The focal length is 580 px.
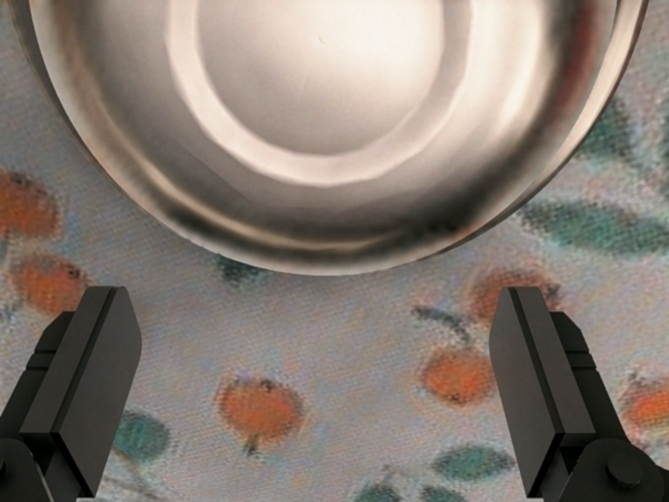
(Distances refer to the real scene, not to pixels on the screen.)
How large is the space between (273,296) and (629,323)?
99 mm

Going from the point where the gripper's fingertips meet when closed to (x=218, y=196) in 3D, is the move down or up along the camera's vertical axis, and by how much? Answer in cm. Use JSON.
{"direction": "up", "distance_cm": 2.0}

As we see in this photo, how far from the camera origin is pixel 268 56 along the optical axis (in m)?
0.08

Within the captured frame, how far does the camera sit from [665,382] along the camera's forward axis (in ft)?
0.57

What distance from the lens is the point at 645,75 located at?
0.420 feet

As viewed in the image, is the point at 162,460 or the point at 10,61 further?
the point at 162,460

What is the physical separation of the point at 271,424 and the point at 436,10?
0.14 m

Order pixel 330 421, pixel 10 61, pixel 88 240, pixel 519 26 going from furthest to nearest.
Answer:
pixel 330 421, pixel 88 240, pixel 10 61, pixel 519 26

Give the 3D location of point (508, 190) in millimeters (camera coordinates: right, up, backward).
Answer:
(29, 10, -97)

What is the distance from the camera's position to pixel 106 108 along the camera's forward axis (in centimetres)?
8.8

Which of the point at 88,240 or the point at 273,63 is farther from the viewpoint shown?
the point at 88,240

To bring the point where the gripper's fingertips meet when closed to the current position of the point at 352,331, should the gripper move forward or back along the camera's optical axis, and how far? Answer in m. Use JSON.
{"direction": "forward", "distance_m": 0.031}

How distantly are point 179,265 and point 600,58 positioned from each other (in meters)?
0.11

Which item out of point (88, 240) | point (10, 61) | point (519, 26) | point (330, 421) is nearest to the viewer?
point (519, 26)

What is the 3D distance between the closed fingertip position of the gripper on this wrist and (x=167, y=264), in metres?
0.05

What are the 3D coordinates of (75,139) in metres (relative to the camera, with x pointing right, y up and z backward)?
(-0.060, 0.026, -0.135)

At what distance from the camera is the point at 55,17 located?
8.4 centimetres

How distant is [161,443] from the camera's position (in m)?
0.19

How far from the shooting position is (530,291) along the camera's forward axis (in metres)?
0.12

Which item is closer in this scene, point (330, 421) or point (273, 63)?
point (273, 63)

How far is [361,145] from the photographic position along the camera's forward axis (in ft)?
0.30

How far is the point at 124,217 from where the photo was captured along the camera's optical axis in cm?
14.8

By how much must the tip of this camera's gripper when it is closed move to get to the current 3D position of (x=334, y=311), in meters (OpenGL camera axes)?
(0.004, -0.006, -0.028)

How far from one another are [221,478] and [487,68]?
162 mm

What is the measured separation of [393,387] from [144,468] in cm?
8.8

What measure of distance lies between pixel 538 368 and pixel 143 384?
11.9 centimetres

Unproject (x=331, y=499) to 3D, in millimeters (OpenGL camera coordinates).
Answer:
(-1, -85, -200)
